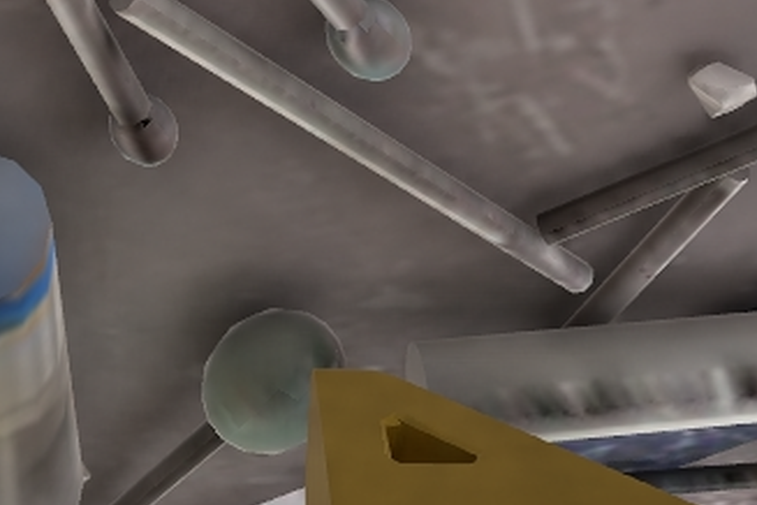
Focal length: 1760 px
How much space is there between your fingertips and the thin metal rod @ column 385, row 154?
=> ~3cm
Tell me the gap between the fingertips and point column 660, row 413.
=> ~4cm
Tell me whether point column 357, row 297 is left or right of the end effector.
=> right
